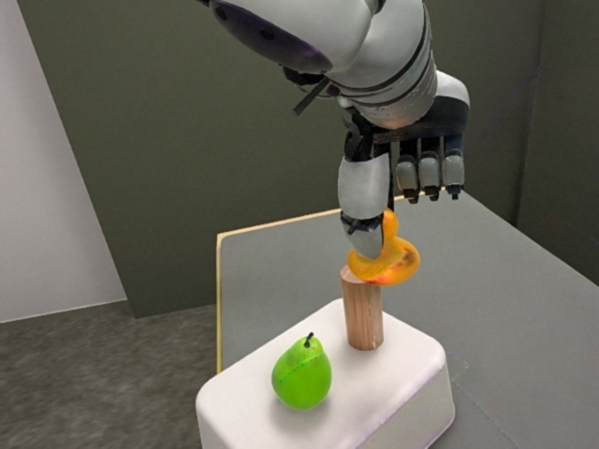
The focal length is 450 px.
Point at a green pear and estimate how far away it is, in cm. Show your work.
Location: (291, 377)
Edge pixels: (287, 349), (319, 404)
Size in the image = sqrt((319 - 287)^2 + (404 - 349)^2) = 64 px
Actual size ≈ 6.3 cm
Depth = focal length * actual size / size in the image = 450 * 6.3 / 64 = 44.3 cm
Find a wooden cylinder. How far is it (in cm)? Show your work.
Location: (360, 325)
Edge pixels: (343, 309), (381, 305)
Size in the image = sqrt((381 - 343)^2 + (309 - 305)^2) = 38 px
Actual size ≈ 4.4 cm
Depth = focal length * actual size / size in the image = 450 * 4.4 / 38 = 52.1 cm
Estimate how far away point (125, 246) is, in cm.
198.1
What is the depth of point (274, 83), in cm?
177.4
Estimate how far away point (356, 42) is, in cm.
14.8
